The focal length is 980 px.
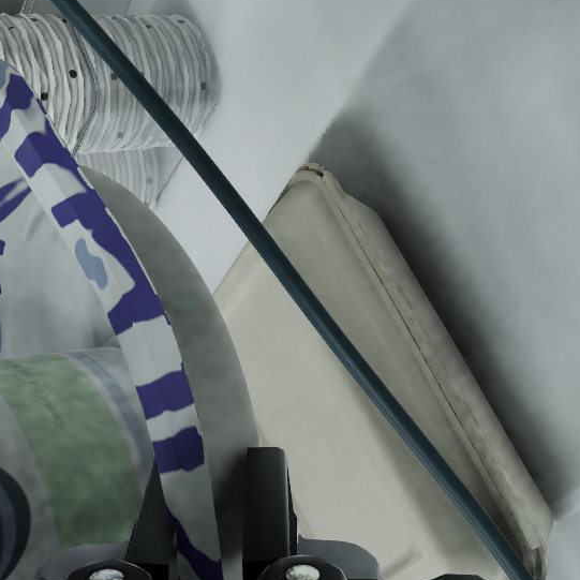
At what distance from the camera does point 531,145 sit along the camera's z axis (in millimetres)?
440

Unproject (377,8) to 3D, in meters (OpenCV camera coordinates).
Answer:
(0.046, -0.147, 0.505)

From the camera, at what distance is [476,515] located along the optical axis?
413 mm

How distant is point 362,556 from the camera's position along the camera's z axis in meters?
0.139

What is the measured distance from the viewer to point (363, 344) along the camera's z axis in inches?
18.11

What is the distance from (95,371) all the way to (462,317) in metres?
0.320

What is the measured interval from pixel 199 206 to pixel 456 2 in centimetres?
27.0

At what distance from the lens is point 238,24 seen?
0.607 m

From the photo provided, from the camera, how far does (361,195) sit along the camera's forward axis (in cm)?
53.9

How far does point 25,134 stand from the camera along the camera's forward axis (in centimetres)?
15.6

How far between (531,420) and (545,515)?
44mm

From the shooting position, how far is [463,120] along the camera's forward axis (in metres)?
0.470

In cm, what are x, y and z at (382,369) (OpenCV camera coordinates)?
(4.3, 3.7, 45.5)

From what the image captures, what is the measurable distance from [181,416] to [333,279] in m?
0.339

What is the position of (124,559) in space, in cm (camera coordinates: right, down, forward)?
(-2.3, 3.8, 13.9)

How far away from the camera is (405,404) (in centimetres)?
44.9
